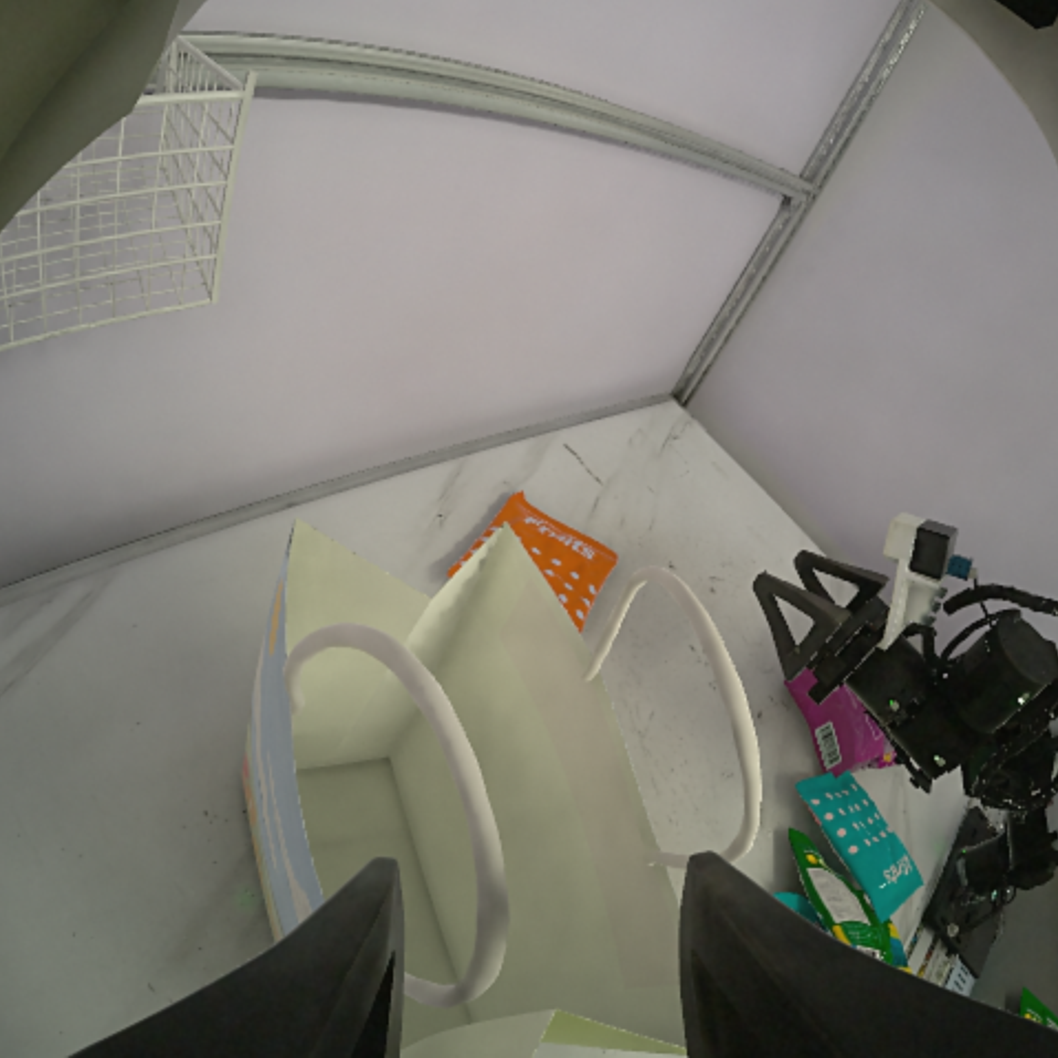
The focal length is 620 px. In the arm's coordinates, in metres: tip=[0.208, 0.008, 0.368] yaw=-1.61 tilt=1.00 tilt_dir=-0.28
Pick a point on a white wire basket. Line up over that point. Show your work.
White wire basket: at (168, 69)
Where the gripper would land: (339, 955)
Error right in the picture ≈ -0.193 m
Error up in the picture ≈ 0.290 m
Picture right, in the arm's axes = (cos(yaw), sin(yaw)) = (cos(-1.61), sin(-1.61)) = (-0.039, -0.999)
Picture up, in the arm's axes = (-sin(yaw), cos(yaw)) = (0.999, -0.039)
Move = error right * picture right + error up * picture up = -0.193 * (-0.039, -0.999) + 0.290 * (0.999, -0.039) = (0.297, 0.181) m
Goal = tip + move = (0.208, 0.008) + (0.297, 0.181) = (0.505, 0.189) m
Distance to move = sqrt(0.297^2 + 0.181^2) = 0.348 m
Lined up before moving (within 0.02 m)? 0.348 >= 0.02, so no
